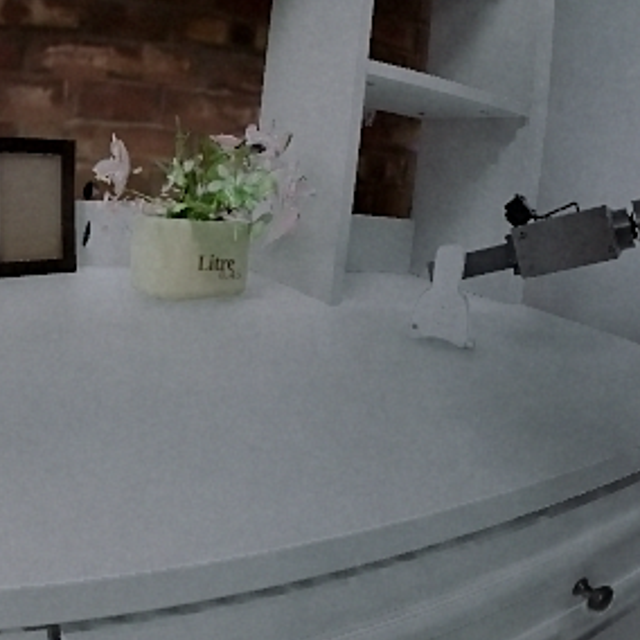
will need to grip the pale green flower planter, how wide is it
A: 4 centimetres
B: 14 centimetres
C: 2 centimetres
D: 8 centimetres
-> D
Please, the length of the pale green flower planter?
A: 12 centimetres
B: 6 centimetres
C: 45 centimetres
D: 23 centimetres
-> A
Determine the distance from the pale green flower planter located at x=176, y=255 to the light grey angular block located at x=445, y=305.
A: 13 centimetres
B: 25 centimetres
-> B
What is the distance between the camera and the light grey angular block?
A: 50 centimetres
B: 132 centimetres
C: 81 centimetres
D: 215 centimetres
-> A
